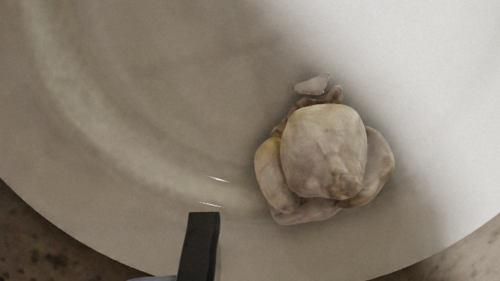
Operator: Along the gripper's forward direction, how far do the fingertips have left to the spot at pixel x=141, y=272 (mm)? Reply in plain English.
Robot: Projected onto the approach axis, the distance from the fingertips to the spot at pixel x=141, y=272 comes to 100 mm.
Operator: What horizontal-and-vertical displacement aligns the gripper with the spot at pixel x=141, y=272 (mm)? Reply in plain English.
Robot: Before approaching the spot at pixel x=141, y=272, the arm must first move 70 mm left and 62 mm down.
